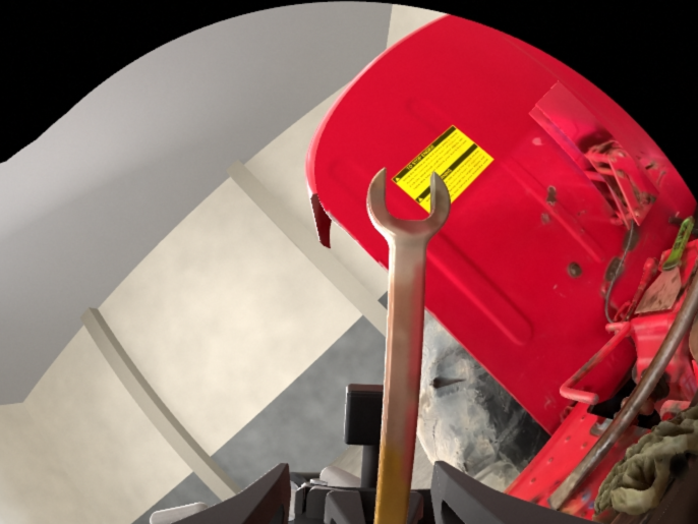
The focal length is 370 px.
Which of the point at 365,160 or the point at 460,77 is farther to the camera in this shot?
the point at 460,77

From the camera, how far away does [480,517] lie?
0.066 metres

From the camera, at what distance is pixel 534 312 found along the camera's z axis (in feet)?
1.770

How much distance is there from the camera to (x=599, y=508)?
0.819ft

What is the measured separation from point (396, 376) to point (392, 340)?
1.4 centimetres

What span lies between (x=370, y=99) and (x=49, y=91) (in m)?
0.705

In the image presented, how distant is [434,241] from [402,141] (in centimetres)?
19.0

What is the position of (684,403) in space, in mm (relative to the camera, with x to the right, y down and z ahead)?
(399, 169, 287)

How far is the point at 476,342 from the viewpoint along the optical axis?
532mm

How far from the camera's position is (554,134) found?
574 mm

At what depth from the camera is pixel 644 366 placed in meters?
0.387

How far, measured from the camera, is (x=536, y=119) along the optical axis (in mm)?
579

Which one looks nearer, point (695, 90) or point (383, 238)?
point (695, 90)

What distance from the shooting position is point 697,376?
10.05 inches

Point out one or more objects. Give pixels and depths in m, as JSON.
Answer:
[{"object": "green rag", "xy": [633, 473], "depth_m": 0.216}, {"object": "red bent lever", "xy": [621, 327], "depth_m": 0.427}, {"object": "pry bar", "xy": [676, 337], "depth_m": 0.308}, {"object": "combination spanner", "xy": [401, 293], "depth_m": 0.141}, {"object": "green handled scraper", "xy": [671, 283], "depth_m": 0.379}]

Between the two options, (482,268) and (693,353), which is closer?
(693,353)

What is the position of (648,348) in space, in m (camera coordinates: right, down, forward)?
(0.418, 0.121, 0.386)

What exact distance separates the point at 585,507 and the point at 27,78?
0.513 m
